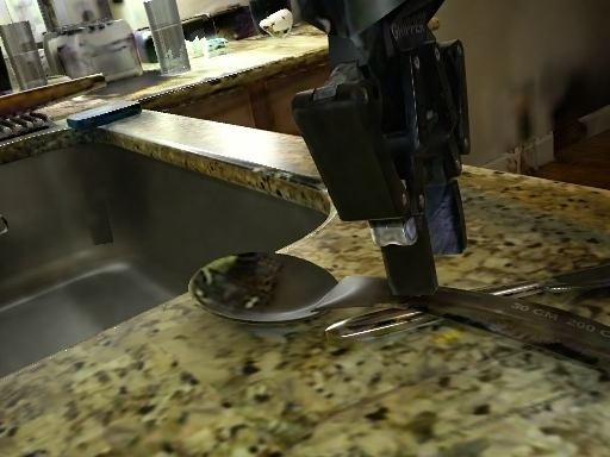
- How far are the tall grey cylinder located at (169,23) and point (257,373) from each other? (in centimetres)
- 126.8cm
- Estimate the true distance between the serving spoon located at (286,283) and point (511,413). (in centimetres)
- 15.9cm
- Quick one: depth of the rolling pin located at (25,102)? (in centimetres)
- 110.6cm
